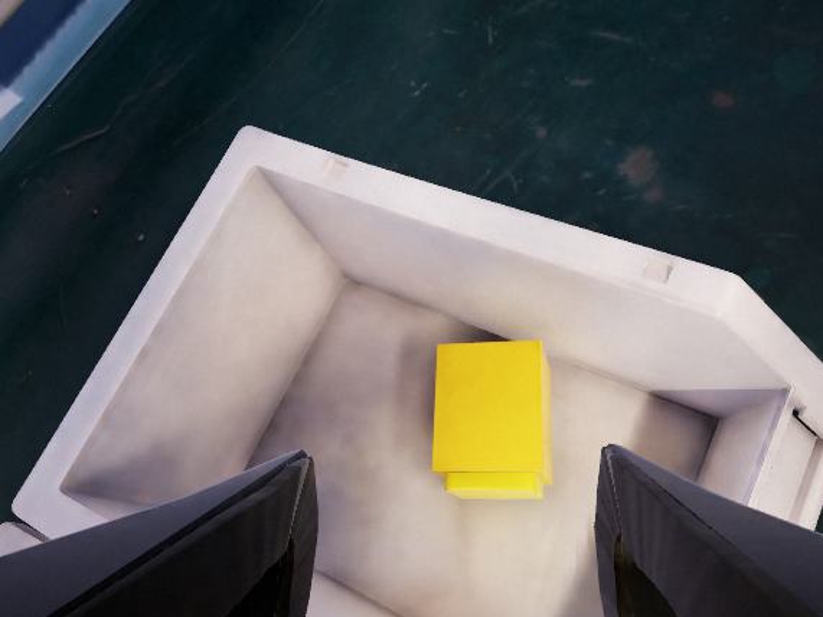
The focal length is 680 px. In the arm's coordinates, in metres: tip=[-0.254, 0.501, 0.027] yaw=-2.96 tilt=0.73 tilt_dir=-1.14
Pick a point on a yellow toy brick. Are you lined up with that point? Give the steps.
Yellow toy brick: pixel (500, 397)
Where the gripper would land, going straight down: (532, 531)
Offset right in the picture ≈ -0.005 m
Offset up in the picture ≈ 0.035 m
Picture right, in the arm's axes = (cos(yaw), sin(yaw)) = (cos(-2.96), sin(-2.96)) = (-0.984, -0.181)
Picture up, in the arm's axes = (-sin(yaw), cos(yaw)) = (0.181, -0.984)
Move = offset right · picture right + offset up · picture up = -0.005 · (-0.984, -0.181) + 0.035 · (0.181, -0.984) = (0.011, -0.034) m
New position = tip + move = (-0.254, 0.501) + (0.011, -0.034) = (-0.243, 0.467) m
Length of the move = √(0.011² + (-0.034)²) = 0.036 m
Lined up (within 0.02 m)? 0.036 ≥ 0.02, so no
